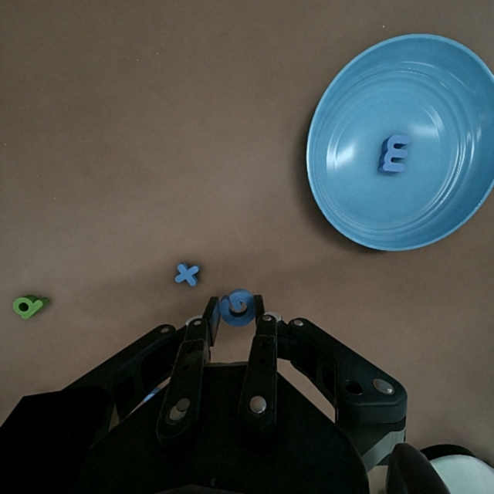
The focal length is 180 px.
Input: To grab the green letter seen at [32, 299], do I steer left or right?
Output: Left, no doubt.
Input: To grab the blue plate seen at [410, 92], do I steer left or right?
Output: Right, no doubt.
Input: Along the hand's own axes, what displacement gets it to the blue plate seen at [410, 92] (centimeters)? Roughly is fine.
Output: Move 18 cm to the right, 21 cm up and 6 cm forward.
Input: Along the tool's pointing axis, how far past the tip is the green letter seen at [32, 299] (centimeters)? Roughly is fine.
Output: Approx. 5 cm.
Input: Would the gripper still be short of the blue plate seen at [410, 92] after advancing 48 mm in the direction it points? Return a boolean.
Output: True
